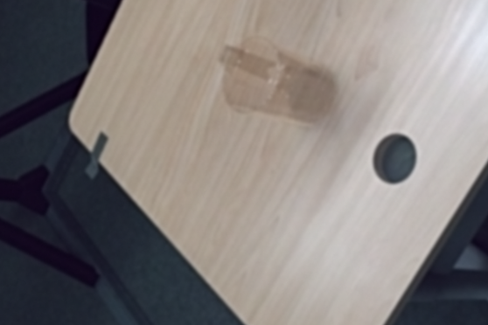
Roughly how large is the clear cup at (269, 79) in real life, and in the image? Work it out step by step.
Real size ≈ 12.1 cm
Edges: (224, 67), (337, 97)
Size in pixels = √((337 - 224)² + (97 - 67)²) = 117 px
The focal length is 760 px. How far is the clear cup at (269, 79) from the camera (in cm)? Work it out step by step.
Depth = focal length × real size / size in pixels = 760 × 12.1 / 117 = 78.6 cm
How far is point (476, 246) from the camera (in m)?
1.332
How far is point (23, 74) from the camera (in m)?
2.433
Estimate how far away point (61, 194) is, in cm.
221.4
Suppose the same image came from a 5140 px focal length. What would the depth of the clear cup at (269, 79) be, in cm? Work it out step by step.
Depth = focal length × real size / size in pixels = 5140 × 12.1 / 117 = 531.6 cm
